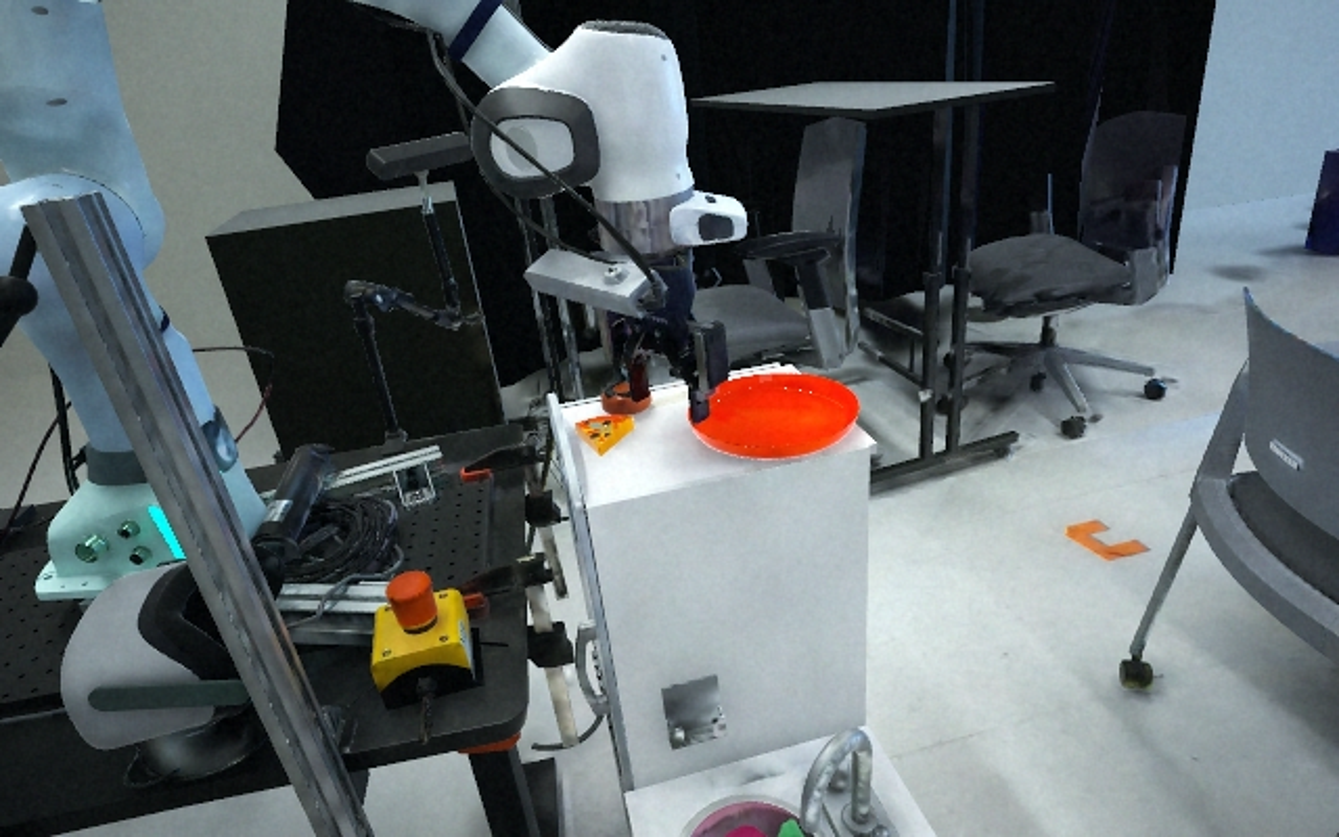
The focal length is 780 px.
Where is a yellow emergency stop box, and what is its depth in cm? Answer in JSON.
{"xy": [423, 649], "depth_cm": 65.4}
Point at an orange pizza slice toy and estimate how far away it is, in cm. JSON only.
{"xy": [595, 430], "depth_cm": 84.8}
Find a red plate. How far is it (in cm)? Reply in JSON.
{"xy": [814, 417], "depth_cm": 84.8}
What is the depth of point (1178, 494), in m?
2.06
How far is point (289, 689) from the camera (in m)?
0.57
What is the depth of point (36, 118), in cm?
63.8
